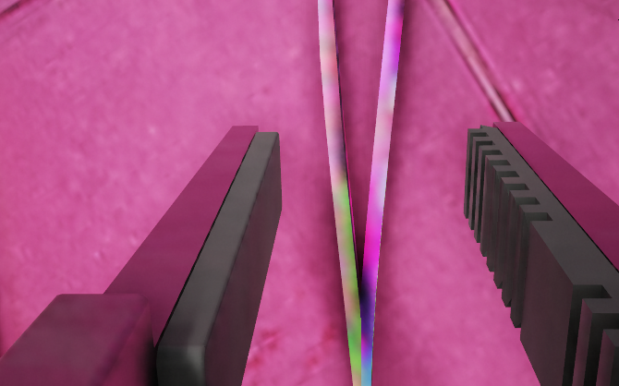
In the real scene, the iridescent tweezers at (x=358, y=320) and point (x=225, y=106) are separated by 4.3 centimeters, point to point.
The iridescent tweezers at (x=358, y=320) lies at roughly 11.0 centimeters from the camera.
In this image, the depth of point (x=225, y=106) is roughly 12.0 centimeters.
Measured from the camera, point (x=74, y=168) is 12.4 centimeters away.
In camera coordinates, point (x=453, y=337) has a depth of 11.5 centimeters.
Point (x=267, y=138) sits 9.0 centimeters from the camera.
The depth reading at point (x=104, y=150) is 12.3 centimeters.
